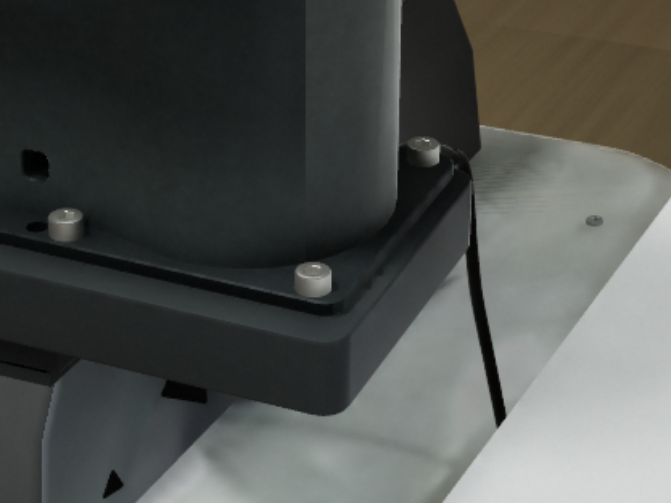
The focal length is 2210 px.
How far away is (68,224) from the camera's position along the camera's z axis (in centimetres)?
52.3

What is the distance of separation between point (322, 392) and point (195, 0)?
0.306 feet

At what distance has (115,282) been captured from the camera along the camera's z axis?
1.695 feet

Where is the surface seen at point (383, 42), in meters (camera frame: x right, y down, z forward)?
(0.011, -0.048, 0.506)

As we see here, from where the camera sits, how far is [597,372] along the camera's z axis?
59.3 centimetres

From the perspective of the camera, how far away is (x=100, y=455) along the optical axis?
0.813 m

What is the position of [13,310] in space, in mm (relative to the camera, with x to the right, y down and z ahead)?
(-76, 14, 527)

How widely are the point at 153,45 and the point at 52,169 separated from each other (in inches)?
2.02

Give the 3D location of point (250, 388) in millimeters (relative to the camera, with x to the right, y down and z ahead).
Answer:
(-20, 31, 509)

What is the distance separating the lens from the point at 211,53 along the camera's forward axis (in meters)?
0.487

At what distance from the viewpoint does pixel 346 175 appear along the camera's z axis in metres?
0.512

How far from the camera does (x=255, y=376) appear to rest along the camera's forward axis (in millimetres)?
507

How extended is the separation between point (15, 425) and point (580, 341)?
0.825 ft

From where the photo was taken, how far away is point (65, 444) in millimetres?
788

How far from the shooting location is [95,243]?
0.524 meters
